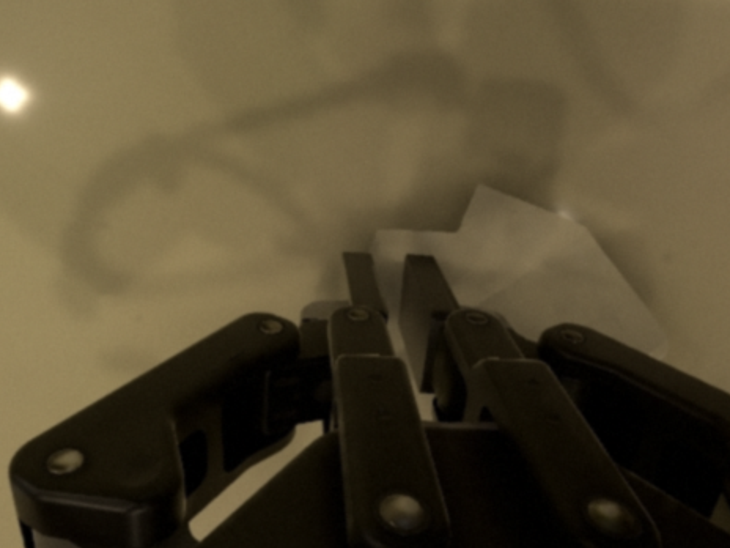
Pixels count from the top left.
Is it the surface at (439,273) or the surface at (334,487) that's closer to the camera?
surface at (334,487)
does the surface at (272,429) sit further than 8 centimetres away from the lens
(yes/no)
Yes.
Distance from camera to the surface at (345,336): does it exceed 30 centimetres? (yes/no)
No.
The surface at (88,503) is how far from the camera in centimetres? Digits only.
7.5
